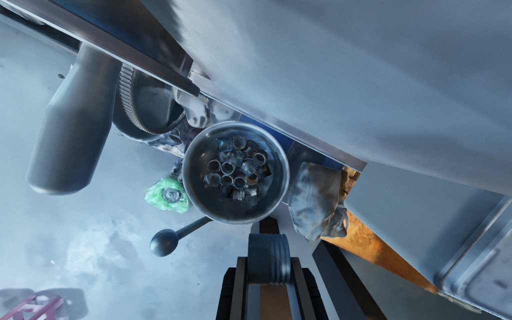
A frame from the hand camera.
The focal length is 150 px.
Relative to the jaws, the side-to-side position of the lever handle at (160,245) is 6.3in left.
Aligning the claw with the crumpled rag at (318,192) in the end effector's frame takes 4.2in right and 2.1in down.
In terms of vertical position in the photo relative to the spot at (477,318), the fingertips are further up.
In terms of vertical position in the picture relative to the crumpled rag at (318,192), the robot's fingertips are further down.
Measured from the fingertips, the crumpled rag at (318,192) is 8.3in away.
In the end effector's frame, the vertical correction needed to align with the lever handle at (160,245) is 4.5in down.
